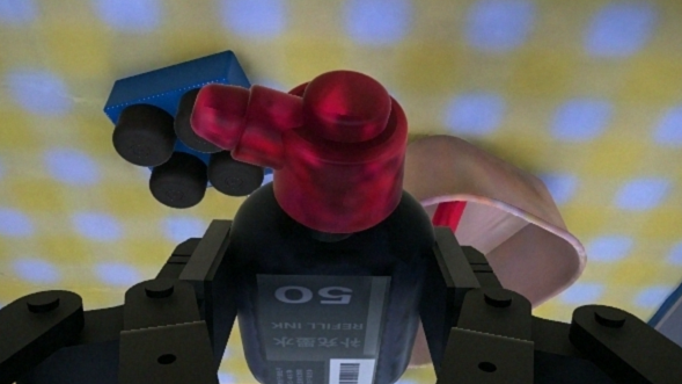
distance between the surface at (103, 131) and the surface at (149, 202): 5.9 centimeters
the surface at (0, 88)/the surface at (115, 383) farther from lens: the surface at (0, 88)
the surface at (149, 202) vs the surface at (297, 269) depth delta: 24.2 centimeters
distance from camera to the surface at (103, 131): 32.7 centimeters
